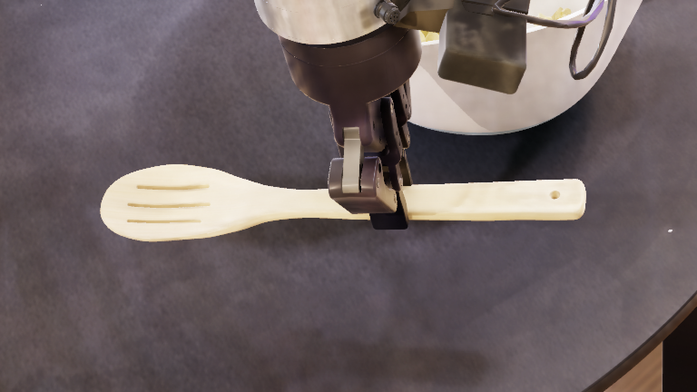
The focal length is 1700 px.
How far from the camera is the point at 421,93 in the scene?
1.12 metres

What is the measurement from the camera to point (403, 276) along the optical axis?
3.710ft

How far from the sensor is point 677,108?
1.22 meters

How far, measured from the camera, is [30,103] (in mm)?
1282

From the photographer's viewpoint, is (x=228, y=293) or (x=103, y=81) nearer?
(x=228, y=293)

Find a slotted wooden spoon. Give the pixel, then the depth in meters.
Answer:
[184,209], 1.058 meters

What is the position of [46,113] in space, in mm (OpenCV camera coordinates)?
(-226, -61, 1272)

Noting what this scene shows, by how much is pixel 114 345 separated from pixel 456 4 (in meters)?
0.38

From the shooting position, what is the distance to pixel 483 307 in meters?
1.11

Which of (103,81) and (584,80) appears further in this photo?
(103,81)

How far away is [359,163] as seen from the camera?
926 mm

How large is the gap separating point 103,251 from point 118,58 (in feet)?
0.66

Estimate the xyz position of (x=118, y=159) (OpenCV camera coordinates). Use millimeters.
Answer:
(-167, -27, 1232)

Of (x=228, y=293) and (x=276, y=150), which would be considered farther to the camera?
(x=276, y=150)

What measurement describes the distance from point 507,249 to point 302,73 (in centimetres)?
28.5

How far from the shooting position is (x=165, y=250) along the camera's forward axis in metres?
1.17

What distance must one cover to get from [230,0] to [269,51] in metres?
0.07

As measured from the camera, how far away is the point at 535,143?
47.50 inches
